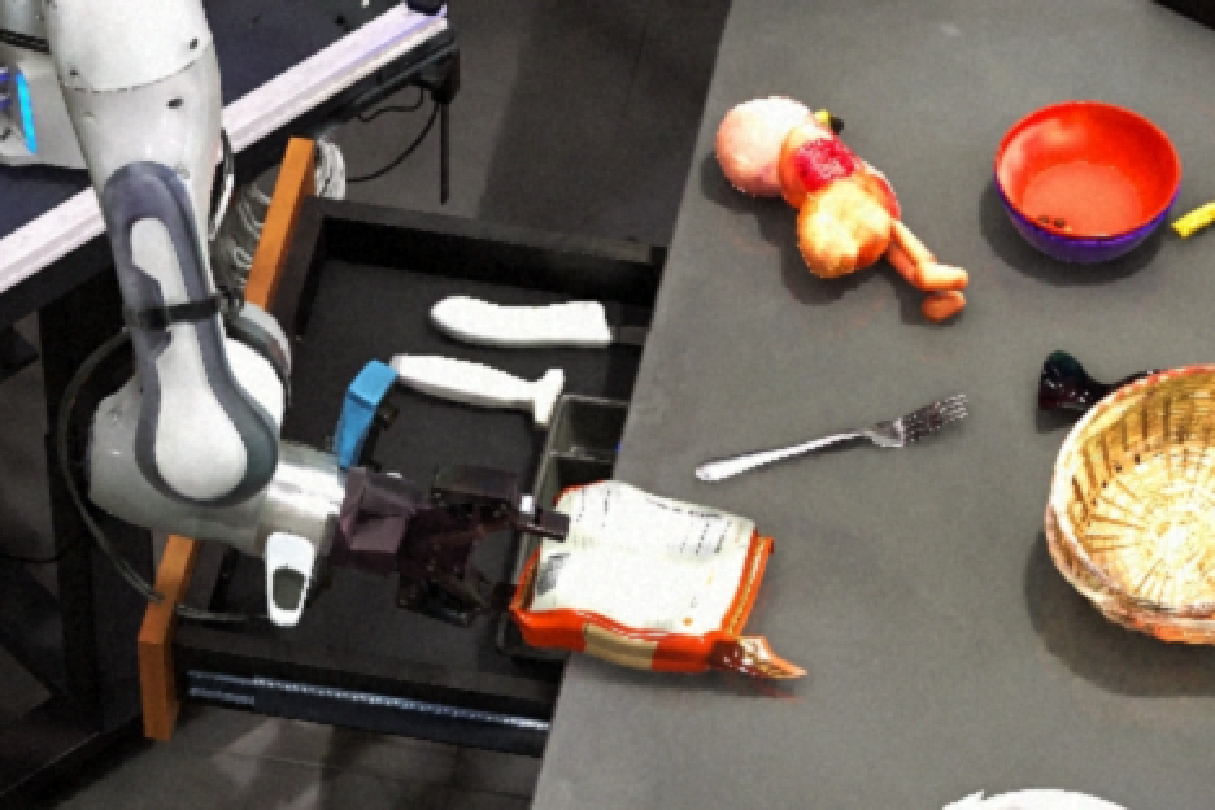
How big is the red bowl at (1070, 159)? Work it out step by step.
Physical span ≈ 13.8 cm
Edge pixels: (996, 171), (1181, 171)
Span in the image = 1181 - 996 = 185 px
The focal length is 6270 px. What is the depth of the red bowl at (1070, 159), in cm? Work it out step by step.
Distance = focal length × physical span / span in the image = 6270 × 13.8 / 185 = 467.7 cm
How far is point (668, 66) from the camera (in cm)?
612.0
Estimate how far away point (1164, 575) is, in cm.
450.7
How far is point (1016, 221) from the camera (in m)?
4.70
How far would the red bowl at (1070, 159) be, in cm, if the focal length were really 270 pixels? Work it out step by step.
Distance = focal length × physical span / span in the image = 270 × 13.8 / 185 = 20.1 cm
